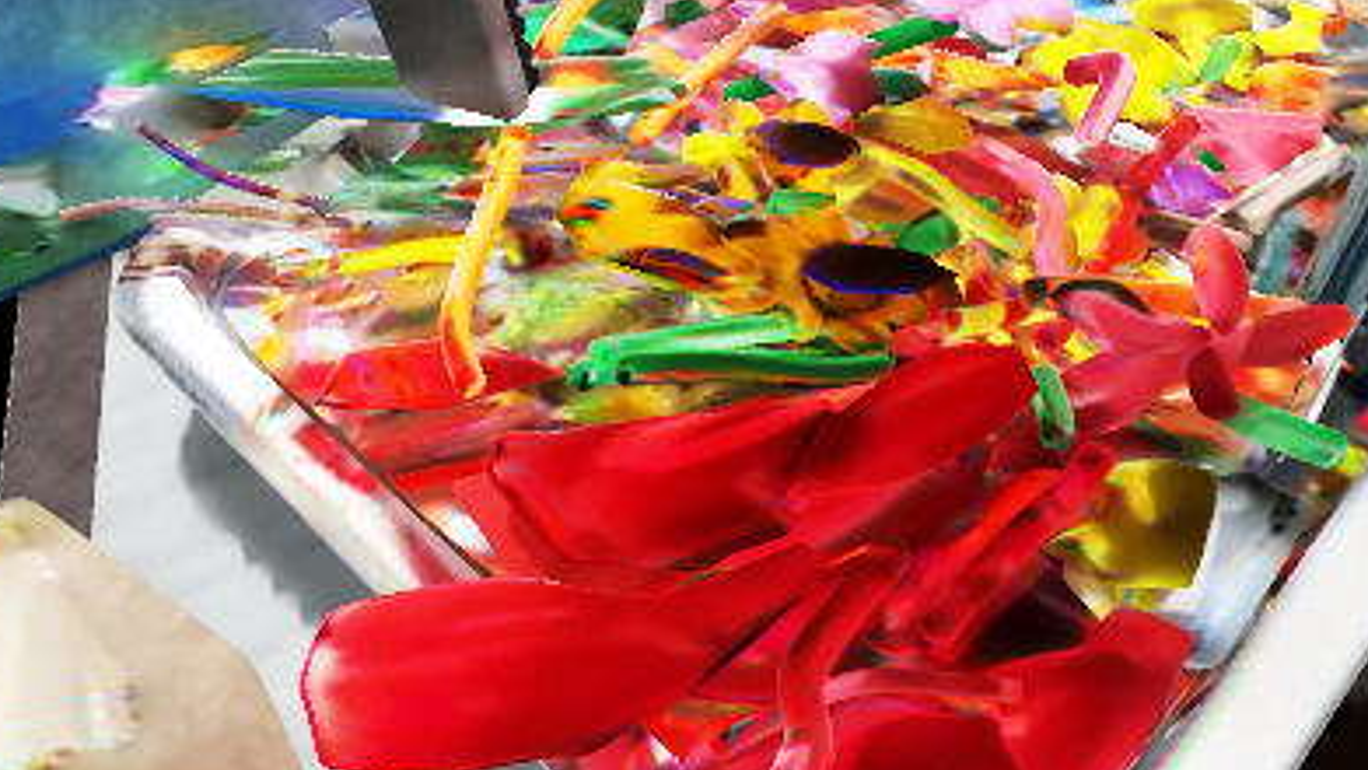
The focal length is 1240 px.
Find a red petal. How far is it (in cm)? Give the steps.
Location: (946, 386)
Edge pixels: (801, 469), (1028, 364)
Size in the image = sqrt((1028 - 801)^2 + (469 - 364)^2) = 250 px
Physical size: about 5.0 cm
Distance = focal length * physical size / size in the image = 1240 * 5.0 / 250 = 24.8 cm
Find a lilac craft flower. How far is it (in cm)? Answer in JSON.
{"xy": [1005, 5], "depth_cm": 30.5}
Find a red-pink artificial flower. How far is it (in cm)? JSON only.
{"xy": [1096, 386], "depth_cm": 24.8}
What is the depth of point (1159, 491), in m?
0.253
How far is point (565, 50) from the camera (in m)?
0.343
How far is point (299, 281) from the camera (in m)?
0.355
